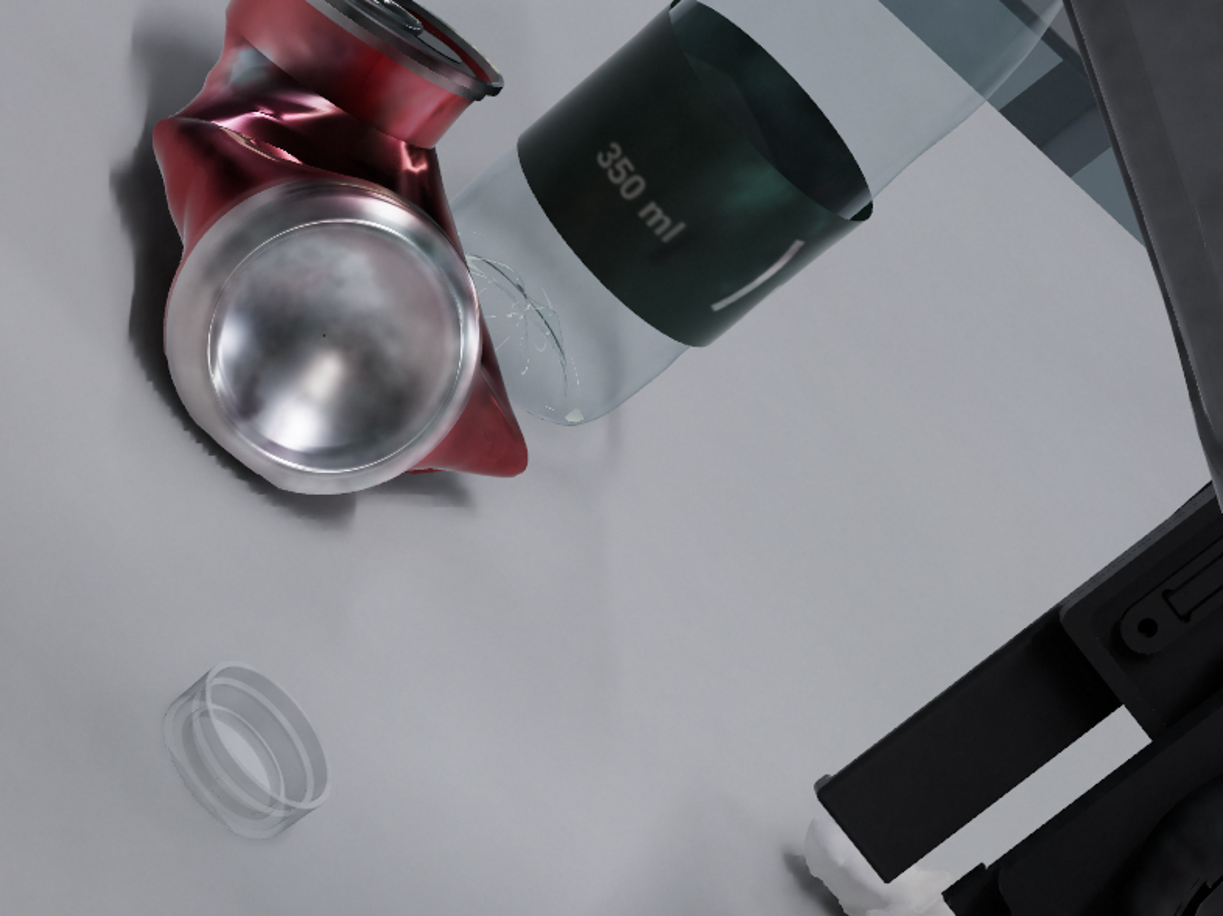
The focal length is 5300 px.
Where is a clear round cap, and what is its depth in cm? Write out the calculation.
Position in the image: (220, 741)
Opposite edges: (195, 683), (298, 820)
Apparent span = sqrt((298 - 195)**2 + (820 - 683)**2) = 171 px
Physical span ~ 3.0 cm
Depth = focal length * physical span / apparent span = 5300 * 3.0 / 171 = 93.0 cm
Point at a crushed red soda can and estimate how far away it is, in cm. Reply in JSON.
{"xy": [321, 192], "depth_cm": 96.9}
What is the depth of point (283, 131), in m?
1.006
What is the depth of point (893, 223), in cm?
128.7
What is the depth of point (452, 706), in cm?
99.9
